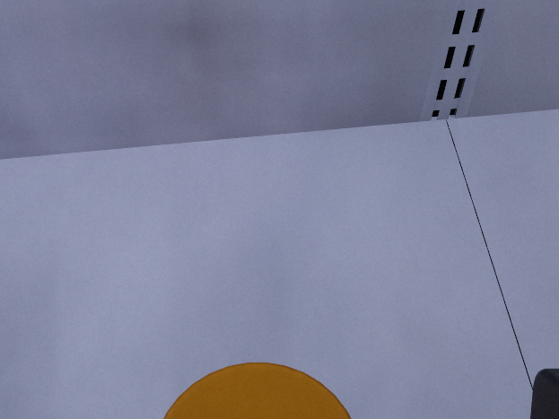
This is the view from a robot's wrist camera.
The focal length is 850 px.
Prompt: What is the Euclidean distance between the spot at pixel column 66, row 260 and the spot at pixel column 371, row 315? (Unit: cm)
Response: Just about 16.3 centimetres.

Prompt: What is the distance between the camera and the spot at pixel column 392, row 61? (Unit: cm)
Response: Roughly 46.7 centimetres.

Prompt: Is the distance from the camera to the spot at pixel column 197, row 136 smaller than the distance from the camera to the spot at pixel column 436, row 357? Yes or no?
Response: No

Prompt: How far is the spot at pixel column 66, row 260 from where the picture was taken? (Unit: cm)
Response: 45.2 centimetres, roughly.

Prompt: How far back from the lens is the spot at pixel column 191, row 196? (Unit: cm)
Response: Maybe 47.8 centimetres.

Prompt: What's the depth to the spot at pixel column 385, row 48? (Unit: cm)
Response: It's 45.9 centimetres away.

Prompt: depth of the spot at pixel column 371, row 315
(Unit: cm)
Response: The spot at pixel column 371, row 315 sits about 43.6 centimetres away.

